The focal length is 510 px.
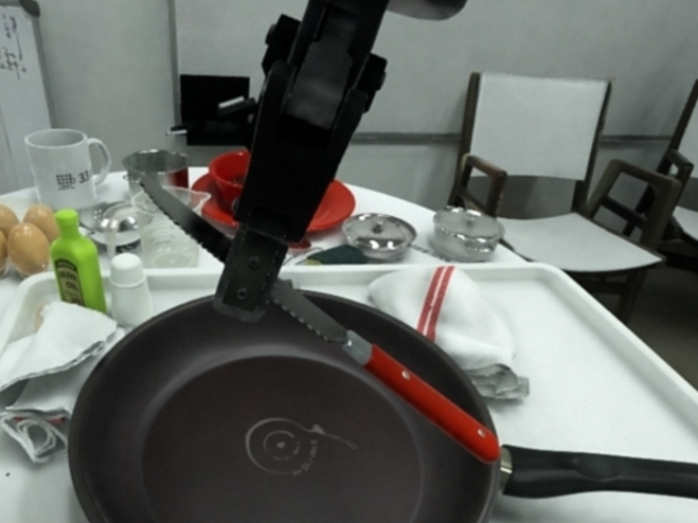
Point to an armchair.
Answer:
(558, 147)

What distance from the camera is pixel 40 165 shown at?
26.68 inches

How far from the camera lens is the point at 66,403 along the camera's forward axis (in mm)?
353

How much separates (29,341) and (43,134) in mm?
402

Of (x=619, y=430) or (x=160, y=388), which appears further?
(x=619, y=430)

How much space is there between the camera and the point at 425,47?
168.5cm

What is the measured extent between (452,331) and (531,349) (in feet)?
0.379

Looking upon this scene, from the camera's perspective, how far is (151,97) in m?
1.513

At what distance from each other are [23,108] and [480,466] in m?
1.560

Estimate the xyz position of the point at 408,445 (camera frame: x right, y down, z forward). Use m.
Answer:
(0.049, 0.156, 0.427)

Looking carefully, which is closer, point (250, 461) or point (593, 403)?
point (250, 461)

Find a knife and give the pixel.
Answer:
(442, 410)

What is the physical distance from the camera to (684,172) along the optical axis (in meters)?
1.754

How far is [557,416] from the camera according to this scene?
492mm

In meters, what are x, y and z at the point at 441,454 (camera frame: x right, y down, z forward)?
(0.073, 0.158, 0.414)

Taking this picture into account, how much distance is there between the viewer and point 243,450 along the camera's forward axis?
393 mm

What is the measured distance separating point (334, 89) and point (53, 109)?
5.212 feet

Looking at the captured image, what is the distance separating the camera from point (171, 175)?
28.56 inches

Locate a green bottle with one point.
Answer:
(77, 258)

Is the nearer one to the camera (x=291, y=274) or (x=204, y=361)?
(x=204, y=361)
